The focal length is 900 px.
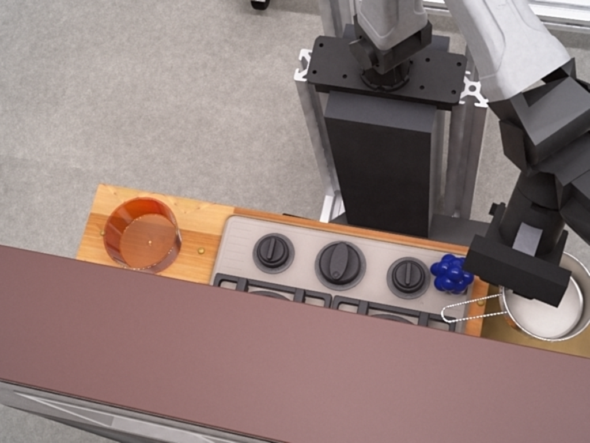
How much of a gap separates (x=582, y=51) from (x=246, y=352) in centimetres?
139.4

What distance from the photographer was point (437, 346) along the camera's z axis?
1.907ft

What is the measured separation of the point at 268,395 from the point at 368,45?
55.6 centimetres

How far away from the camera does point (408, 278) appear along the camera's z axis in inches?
41.29

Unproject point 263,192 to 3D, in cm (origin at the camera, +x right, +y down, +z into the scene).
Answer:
(-6.2, -5.6, 176.9)

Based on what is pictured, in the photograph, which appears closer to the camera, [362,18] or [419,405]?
[419,405]

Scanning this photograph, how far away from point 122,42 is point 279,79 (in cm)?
35.8

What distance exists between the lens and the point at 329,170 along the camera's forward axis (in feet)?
4.94

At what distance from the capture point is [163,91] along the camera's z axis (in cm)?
187.4

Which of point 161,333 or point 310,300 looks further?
point 310,300

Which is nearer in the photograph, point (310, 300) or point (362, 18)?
point (362, 18)

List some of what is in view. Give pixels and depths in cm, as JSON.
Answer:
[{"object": "blue fruit", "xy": [455, 284], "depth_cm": 104.0}, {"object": "knob", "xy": [332, 263], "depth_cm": 106.8}]

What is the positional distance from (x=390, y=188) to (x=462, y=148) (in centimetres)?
12.4

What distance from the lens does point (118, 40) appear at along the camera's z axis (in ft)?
6.33

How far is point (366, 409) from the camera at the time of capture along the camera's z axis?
57.4cm

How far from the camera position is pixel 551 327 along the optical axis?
38.46 inches

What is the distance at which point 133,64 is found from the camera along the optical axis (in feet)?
6.25

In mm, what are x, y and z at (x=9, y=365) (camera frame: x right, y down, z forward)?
(-195, 98, 614)
